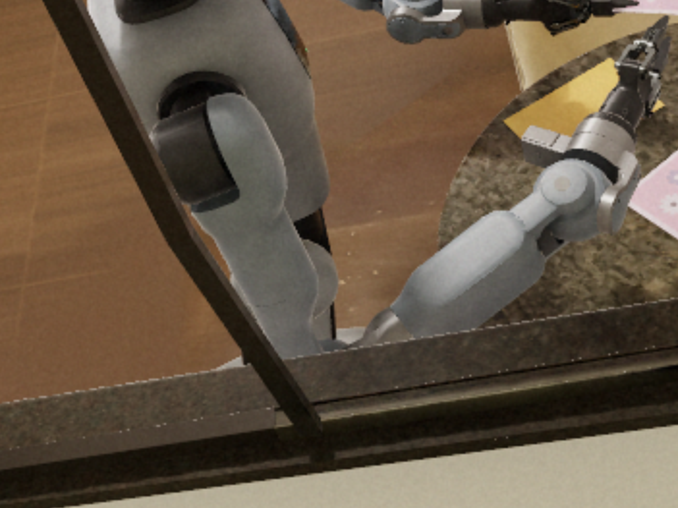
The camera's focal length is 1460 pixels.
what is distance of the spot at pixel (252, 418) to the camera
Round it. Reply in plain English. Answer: Maybe 1.5 m.
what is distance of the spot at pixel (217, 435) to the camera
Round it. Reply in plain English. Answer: Maybe 1.5 m.
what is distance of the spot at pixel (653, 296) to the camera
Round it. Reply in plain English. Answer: Maybe 1.9 m.
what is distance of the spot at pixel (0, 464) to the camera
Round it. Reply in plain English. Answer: Maybe 1.5 m.
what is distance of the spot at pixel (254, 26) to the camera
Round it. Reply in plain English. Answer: Maybe 1.6 m.
